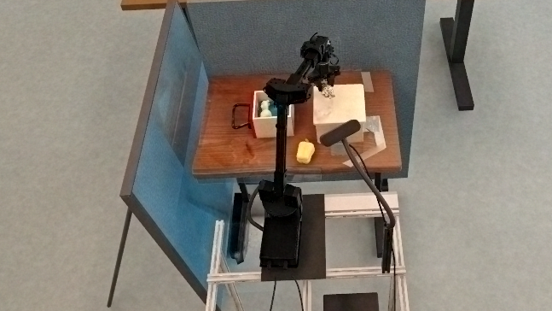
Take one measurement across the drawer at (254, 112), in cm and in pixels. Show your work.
Real size ≈ 14.2 cm
Opposite edges: (254, 91), (254, 138)
Size in the image = 138 - 91 = 47 px
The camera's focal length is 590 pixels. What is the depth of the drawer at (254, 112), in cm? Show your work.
Distance = focal length · real size / size in the image = 590 · 14.2 / 47 = 178.3 cm
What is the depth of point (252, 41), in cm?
183.1
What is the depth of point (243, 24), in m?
1.778
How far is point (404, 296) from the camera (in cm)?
145.6
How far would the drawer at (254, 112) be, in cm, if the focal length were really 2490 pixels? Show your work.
Distance = focal length · real size / size in the image = 2490 · 14.2 / 47 = 752.3 cm
